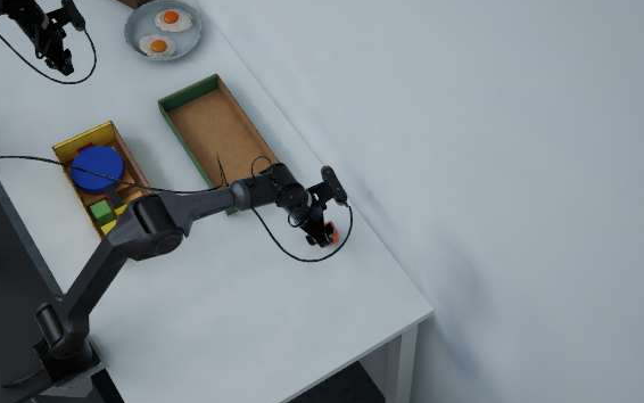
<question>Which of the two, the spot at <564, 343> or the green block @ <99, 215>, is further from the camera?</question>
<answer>That's the green block @ <99, 215>.</answer>
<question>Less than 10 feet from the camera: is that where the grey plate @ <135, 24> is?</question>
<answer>yes</answer>
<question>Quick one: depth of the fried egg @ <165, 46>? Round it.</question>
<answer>It's about 8 feet away.</answer>
